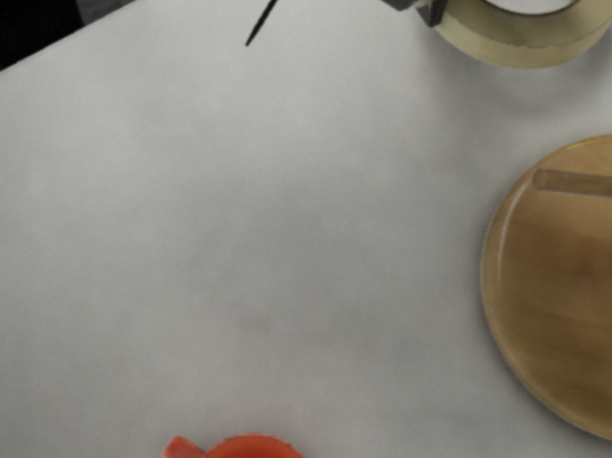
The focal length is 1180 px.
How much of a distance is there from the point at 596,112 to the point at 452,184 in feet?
0.301

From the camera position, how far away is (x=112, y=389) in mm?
579

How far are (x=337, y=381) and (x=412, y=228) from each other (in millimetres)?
89

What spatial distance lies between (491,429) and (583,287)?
8.5 cm

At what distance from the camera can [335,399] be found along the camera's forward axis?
0.580 metres

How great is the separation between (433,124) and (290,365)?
151 millimetres

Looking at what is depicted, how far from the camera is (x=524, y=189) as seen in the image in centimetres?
60.4

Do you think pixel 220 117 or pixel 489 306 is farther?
pixel 220 117

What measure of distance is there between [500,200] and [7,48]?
50.1cm

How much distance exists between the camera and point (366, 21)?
2.129 ft

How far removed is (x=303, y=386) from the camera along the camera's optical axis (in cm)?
58.2

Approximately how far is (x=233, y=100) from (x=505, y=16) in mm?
150

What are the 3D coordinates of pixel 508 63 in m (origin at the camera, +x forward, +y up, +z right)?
(0.611, 0.087, 0.106)

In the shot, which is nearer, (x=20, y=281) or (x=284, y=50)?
(x=20, y=281)

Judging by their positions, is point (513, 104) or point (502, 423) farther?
point (513, 104)

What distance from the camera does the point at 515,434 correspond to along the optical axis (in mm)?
576

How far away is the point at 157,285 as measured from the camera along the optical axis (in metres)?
0.597

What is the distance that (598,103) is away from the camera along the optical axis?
636 mm

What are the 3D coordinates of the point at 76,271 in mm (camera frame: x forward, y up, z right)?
(598, -21, -114)

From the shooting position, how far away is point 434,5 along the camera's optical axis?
58.9cm

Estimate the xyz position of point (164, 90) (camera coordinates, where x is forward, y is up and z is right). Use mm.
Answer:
(632, 74, -75)
